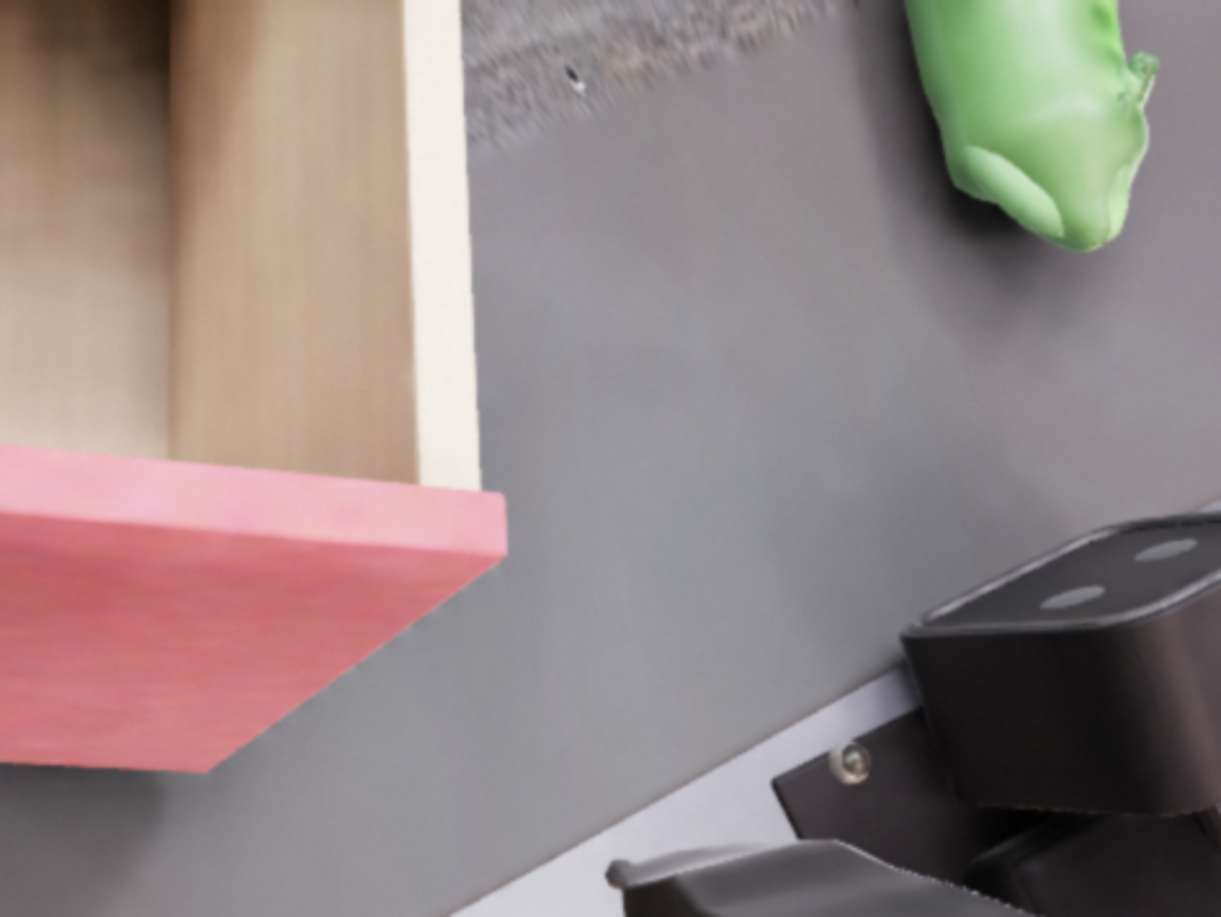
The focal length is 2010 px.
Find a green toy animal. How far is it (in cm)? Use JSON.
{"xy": [1026, 96], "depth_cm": 29.5}
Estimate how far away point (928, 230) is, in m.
0.31
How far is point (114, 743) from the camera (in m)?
0.22
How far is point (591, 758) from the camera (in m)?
0.27
